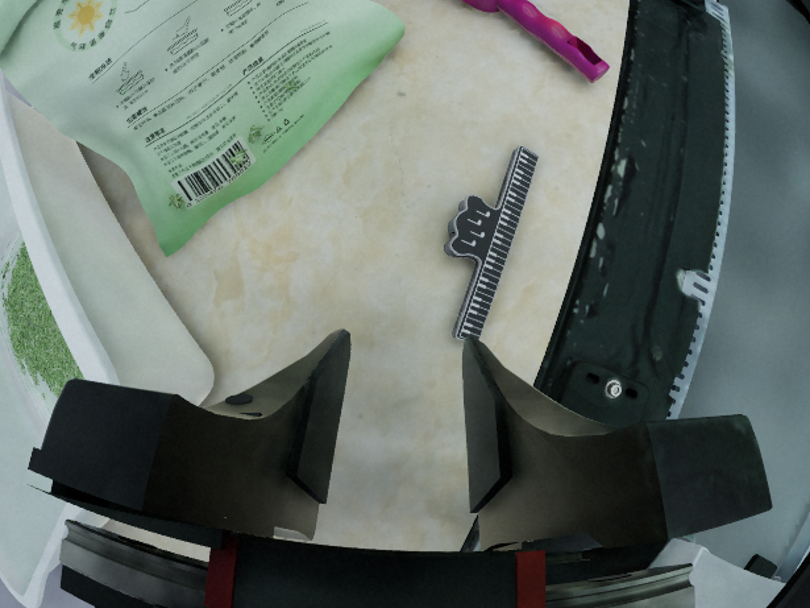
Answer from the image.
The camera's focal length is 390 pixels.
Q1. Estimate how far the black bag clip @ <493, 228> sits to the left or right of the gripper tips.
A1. right 54 mm

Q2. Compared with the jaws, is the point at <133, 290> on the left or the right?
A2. left

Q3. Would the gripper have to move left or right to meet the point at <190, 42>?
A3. left

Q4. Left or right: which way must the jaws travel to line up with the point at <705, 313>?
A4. right

